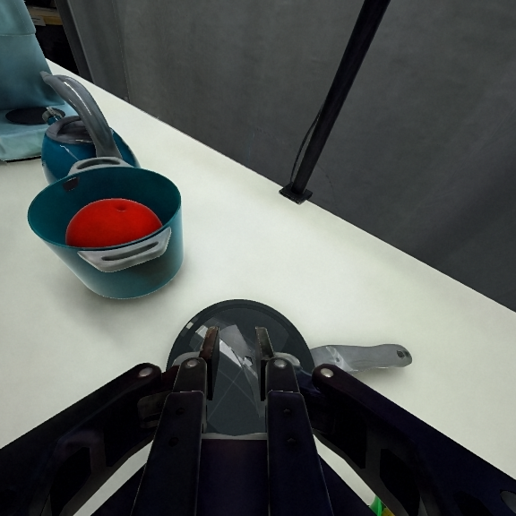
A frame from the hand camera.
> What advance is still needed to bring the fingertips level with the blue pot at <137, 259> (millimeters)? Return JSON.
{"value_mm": 9}
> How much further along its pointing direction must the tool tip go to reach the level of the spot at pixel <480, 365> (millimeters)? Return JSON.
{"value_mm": 67}
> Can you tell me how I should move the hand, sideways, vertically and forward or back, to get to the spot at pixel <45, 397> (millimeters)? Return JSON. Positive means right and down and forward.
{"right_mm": -142, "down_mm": 50, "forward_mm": 11}
